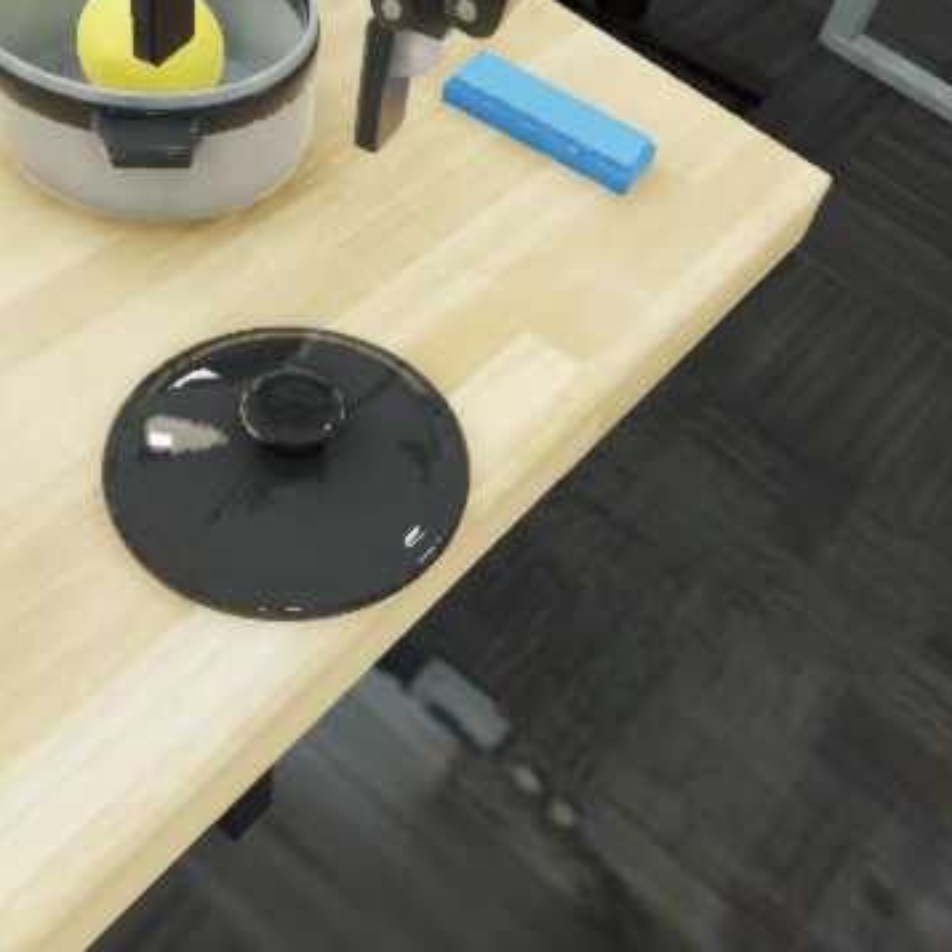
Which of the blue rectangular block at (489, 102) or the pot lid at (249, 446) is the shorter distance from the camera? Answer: pot lid
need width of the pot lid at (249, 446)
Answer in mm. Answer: 118
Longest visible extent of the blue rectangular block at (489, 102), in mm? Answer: 96
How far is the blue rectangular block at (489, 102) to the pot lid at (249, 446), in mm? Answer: 222
